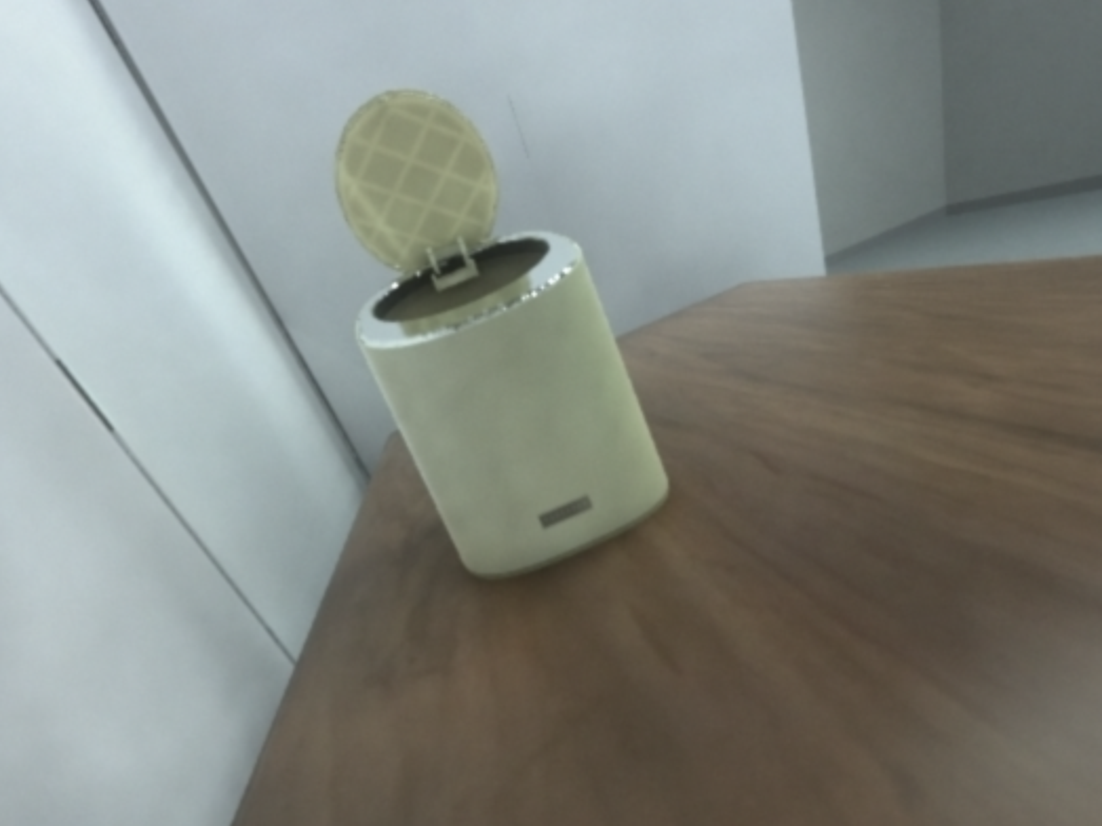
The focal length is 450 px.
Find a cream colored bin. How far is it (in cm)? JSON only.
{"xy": [523, 374], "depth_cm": 20.0}
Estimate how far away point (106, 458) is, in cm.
26.3
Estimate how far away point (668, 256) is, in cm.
66.8
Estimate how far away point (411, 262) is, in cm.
30.8
